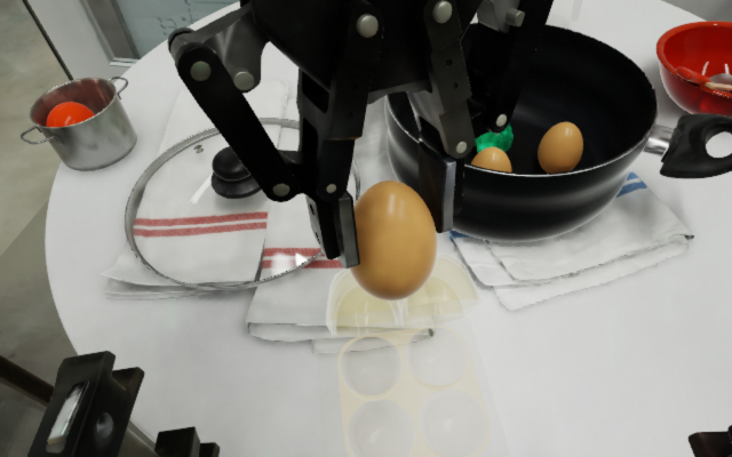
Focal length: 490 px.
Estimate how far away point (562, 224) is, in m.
0.426
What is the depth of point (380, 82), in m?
0.165
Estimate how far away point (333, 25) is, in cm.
14.7
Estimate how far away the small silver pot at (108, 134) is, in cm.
59.8
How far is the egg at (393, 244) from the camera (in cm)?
21.8
